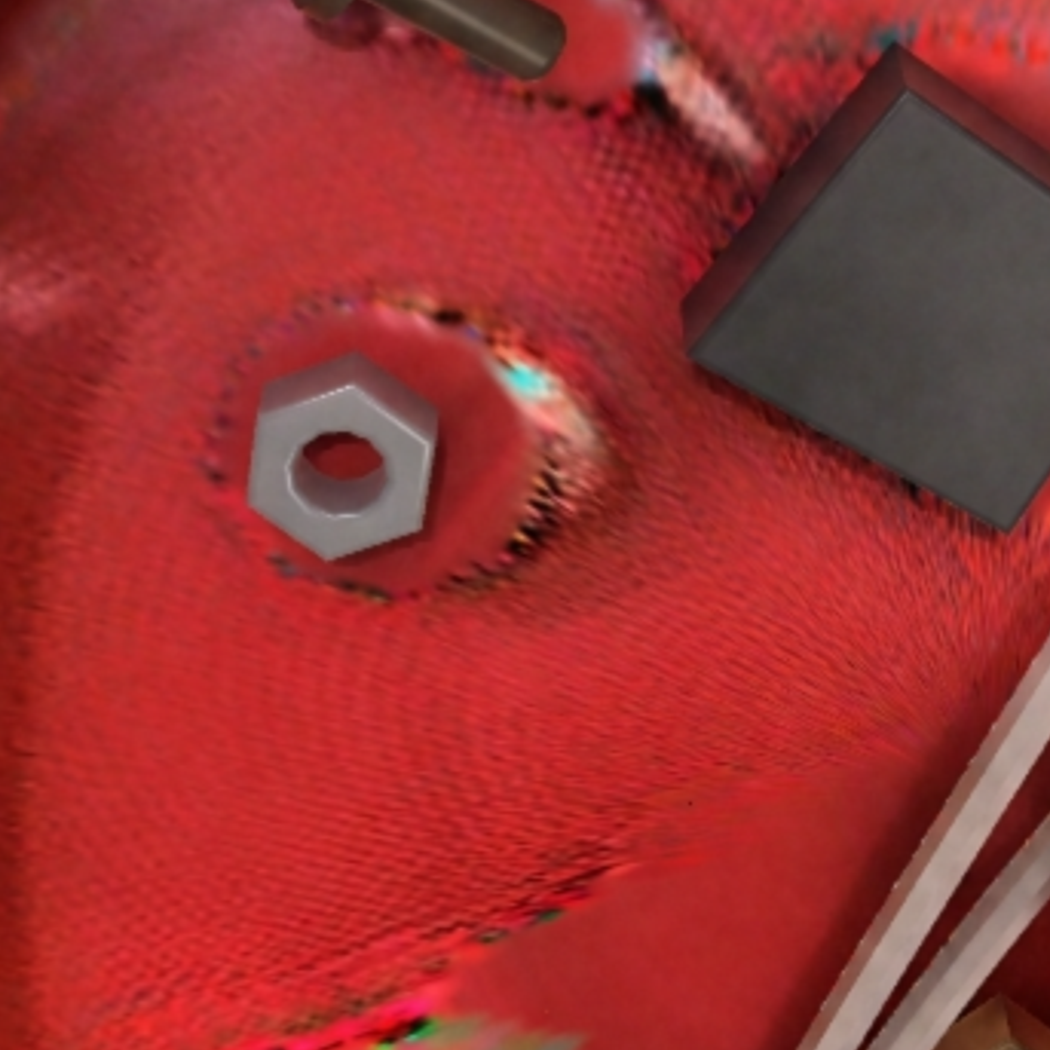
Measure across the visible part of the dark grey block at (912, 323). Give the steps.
True size ≈ 1.3 cm
Edges: (831, 437), (1040, 144)
Size in pixels = sqrt((1040 - 831)^2 + (437 - 144)^2) = 360 px
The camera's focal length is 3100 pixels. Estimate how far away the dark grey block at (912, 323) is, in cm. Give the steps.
Distance from the camera = focal length * true size / size in pixels = 3100 * 1.3 / 360 = 11.2 cm
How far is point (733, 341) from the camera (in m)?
0.108
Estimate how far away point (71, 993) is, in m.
0.128
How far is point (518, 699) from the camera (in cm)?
12.1
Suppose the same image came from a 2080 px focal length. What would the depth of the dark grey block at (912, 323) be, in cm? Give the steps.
Distance from the camera = focal length * true size / size in pixels = 2080 * 1.3 / 360 = 7.5 cm
